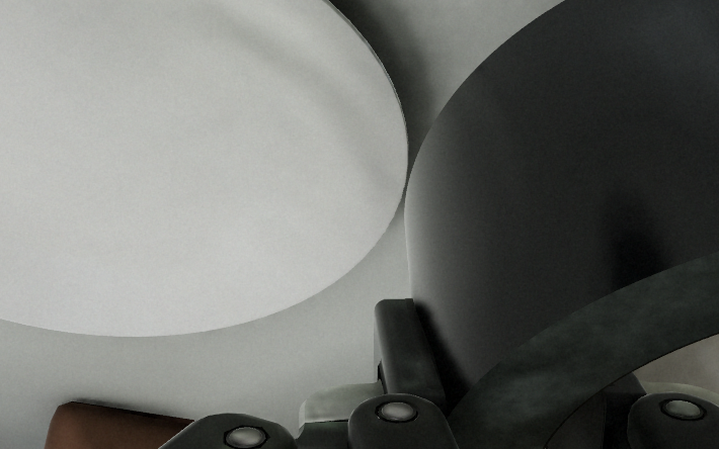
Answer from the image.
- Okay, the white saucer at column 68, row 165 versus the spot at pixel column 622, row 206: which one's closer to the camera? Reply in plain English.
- The spot at pixel column 622, row 206 sits closer.
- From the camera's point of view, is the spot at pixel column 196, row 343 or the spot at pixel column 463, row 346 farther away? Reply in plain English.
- The spot at pixel column 196, row 343 sits farther back.
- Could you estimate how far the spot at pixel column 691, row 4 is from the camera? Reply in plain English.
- About 13.5 centimetres.
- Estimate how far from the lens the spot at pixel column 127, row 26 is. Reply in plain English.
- Estimated at 21.2 centimetres.
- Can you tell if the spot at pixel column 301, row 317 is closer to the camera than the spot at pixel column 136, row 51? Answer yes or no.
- No
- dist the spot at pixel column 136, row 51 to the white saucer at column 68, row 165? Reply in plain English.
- The distance is about 4.3 centimetres.
